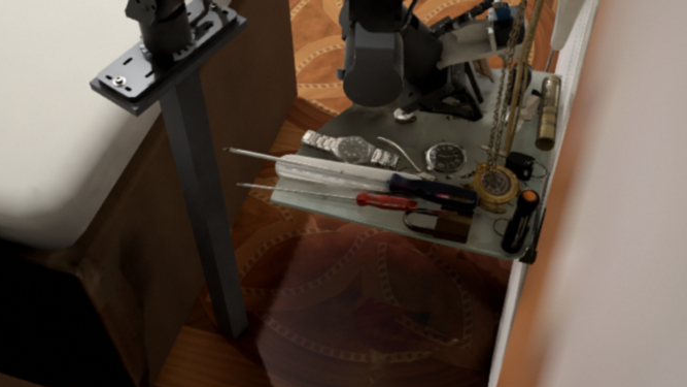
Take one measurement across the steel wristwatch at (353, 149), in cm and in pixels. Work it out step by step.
Actual size ≈ 11.6 cm
Edge pixels: (299, 140), (398, 157)
Size in pixels = √((398 − 299)² + (157 − 140)²) = 100 px
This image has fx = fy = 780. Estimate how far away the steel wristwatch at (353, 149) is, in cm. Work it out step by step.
Distance from the camera = focal length × actual size ÷ size in pixels = 780 × 11.6 ÷ 100 = 90.5 cm
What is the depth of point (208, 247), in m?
1.340
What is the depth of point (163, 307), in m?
1.506
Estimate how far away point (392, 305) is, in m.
1.623
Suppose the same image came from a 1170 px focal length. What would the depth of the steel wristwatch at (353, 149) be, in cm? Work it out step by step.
Distance from the camera = focal length × actual size ÷ size in pixels = 1170 × 11.6 ÷ 100 = 135.7 cm
